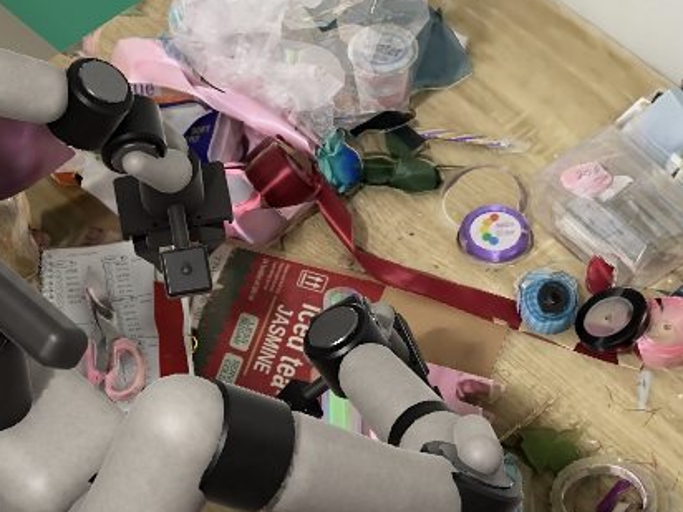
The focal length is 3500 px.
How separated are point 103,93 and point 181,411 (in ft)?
1.80

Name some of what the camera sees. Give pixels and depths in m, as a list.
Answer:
- black ribbon roll (609,328): 3.272 m
- dark green leaves (388,173): 3.427 m
- pink ribbon (236,133): 3.431 m
- dark red ribbon roll (274,179): 3.355 m

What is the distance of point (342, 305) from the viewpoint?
2971mm

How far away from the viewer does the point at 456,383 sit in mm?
3234

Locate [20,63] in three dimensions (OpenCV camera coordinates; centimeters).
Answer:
(-27.4, -16.4, 298.7)

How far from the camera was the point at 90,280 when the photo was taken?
10.930 ft

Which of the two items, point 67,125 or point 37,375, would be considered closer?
point 37,375

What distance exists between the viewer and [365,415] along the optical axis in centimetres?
287.9

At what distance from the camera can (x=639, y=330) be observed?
3.26 meters

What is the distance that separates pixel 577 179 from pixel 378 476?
802 millimetres

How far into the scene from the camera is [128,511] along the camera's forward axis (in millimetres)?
2555

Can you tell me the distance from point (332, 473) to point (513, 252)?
2.620 ft

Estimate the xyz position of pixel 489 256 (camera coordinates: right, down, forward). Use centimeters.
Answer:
(14.2, 0.0, 335.0)

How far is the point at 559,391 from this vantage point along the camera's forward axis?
3255mm

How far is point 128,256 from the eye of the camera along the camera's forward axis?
3361 mm

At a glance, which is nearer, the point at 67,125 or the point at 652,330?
the point at 67,125

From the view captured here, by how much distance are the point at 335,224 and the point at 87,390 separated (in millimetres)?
744

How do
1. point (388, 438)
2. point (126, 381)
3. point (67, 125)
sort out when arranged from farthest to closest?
point (126, 381), point (67, 125), point (388, 438)
